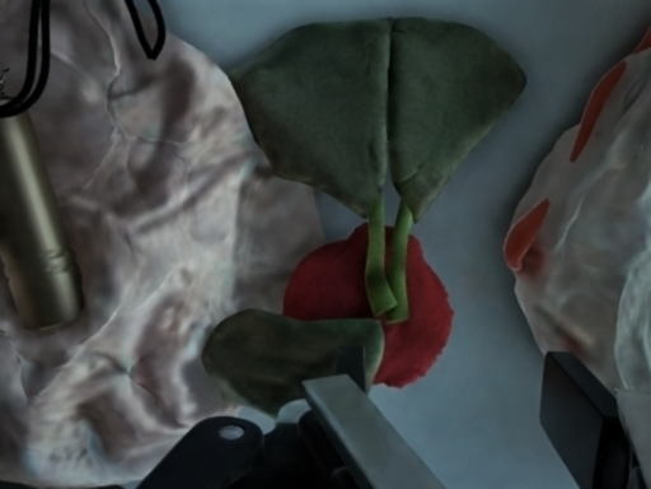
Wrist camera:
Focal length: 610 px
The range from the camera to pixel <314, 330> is 9 inches.
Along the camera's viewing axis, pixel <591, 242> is 11 inches out.
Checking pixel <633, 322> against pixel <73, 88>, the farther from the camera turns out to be pixel <633, 322>.
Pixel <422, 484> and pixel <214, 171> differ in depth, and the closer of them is pixel <422, 484>.
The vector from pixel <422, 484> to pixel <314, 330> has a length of 6 inches.
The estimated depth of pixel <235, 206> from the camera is 11 inches.
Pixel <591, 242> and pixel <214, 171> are 7 inches apart.
